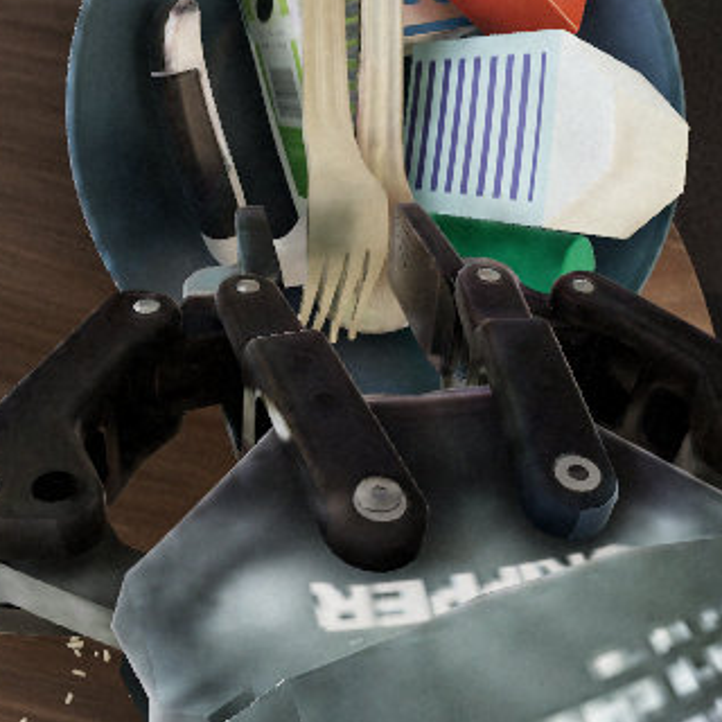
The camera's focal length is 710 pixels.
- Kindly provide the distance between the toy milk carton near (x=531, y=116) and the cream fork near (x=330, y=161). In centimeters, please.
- ~5.5cm
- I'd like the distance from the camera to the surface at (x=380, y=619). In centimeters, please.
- ~7.3cm
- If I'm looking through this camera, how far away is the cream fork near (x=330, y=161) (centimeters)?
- ~18.4cm
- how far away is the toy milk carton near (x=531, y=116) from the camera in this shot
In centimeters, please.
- ~17.0cm
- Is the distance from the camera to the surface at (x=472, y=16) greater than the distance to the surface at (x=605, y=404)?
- Yes
